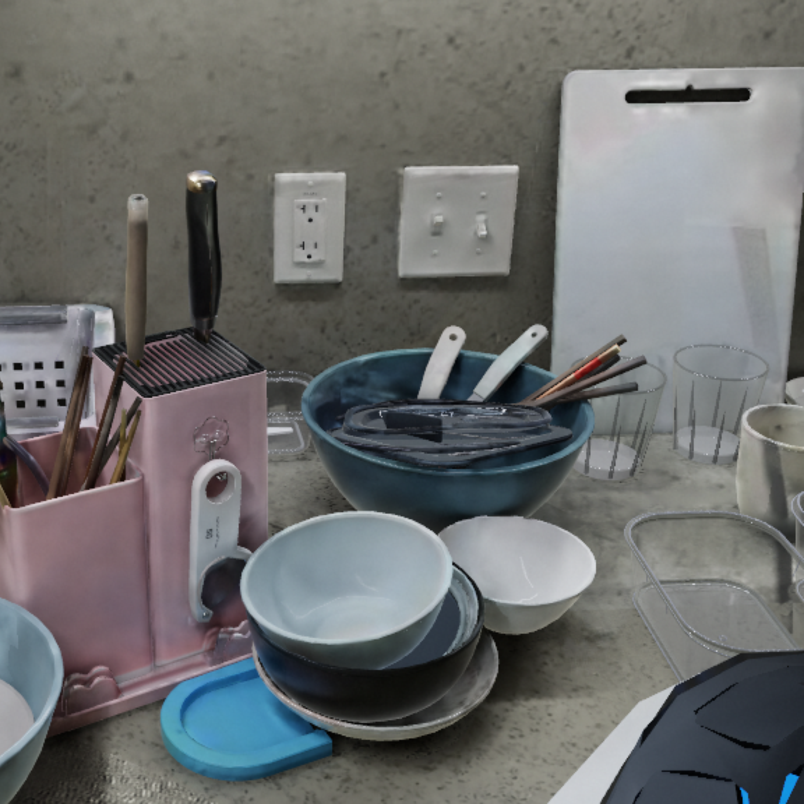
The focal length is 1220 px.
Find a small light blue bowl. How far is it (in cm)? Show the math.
Pixel: (387, 578)
Edge pixels: (243, 570), (442, 603)
Size in pixels = √((442 − 243)² + (603 − 570)²) = 202 px
Actual size ≈ 14.8 cm
Distance from the camera = focal length × actual size / size in pixels = 1220 × 14.8 / 202 = 89.4 cm
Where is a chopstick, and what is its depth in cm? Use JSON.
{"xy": [97, 459], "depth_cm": 82.6}
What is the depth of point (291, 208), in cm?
122.2
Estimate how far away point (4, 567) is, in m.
0.83
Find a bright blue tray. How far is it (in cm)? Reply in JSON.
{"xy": [208, 732], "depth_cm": 85.0}
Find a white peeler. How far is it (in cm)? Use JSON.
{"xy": [211, 552], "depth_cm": 87.1}
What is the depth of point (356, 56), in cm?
117.0
